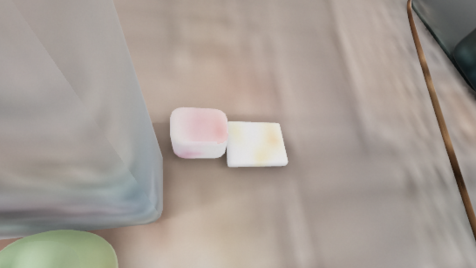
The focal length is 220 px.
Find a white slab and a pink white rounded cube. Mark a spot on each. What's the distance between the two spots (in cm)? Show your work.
White slab: pixel (249, 138), depth ~ 16.6 cm
Pink white rounded cube: pixel (209, 135), depth ~ 14.1 cm
Offset across the image ~ 2.5 cm
Depth offset = 16.6 - 14.1 = 2.5 cm
Straight-line distance = sqrt(offset across the image**2 + depth offset**2) = sqrt(2.5**2 + 2.5**2) = 3.5 cm
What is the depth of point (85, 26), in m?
0.044
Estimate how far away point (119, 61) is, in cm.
6.5
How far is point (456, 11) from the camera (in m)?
0.375
